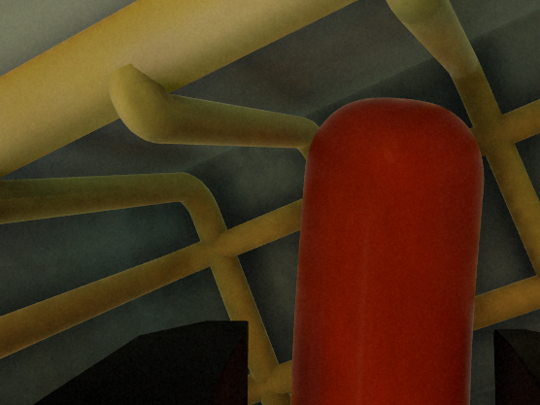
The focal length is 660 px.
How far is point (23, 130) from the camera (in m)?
0.067
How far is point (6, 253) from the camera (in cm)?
10.3
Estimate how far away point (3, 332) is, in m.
0.081
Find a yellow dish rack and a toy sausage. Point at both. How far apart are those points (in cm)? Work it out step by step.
Yellow dish rack: pixel (190, 19), depth ≈ 6.1 cm
Toy sausage: pixel (421, 189), depth ≈ 8.2 cm
Gap across the image ≈ 3.0 cm
Depth gap = 8.2 - 6.1 = 2.1 cm
Distance = √(gap across the image² + depth gap²) = √(3.0² + 2.1²) = 3.7 cm
